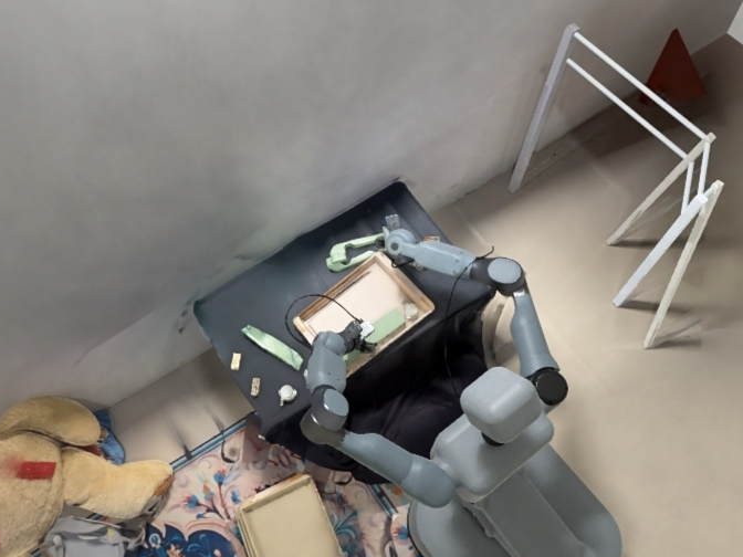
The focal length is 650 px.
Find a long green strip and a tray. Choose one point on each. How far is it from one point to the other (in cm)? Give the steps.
Long green strip: at (261, 338), depth ≈ 224.0 cm
Tray: at (289, 543), depth ≈ 229.7 cm
Offset across the image ≈ 73.0 cm
Depth offset = 229.7 − 224.0 = 5.7 cm
Distance = √(offset across the image² + depth offset²) = √(73.0² + 5.7²) = 73.2 cm
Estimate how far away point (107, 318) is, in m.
2.14
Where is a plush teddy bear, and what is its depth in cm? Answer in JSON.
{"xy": [14, 489], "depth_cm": 208.5}
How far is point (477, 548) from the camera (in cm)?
211.1
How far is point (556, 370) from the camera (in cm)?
182.7
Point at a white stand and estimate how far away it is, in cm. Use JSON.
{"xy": [565, 46], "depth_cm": 226.6}
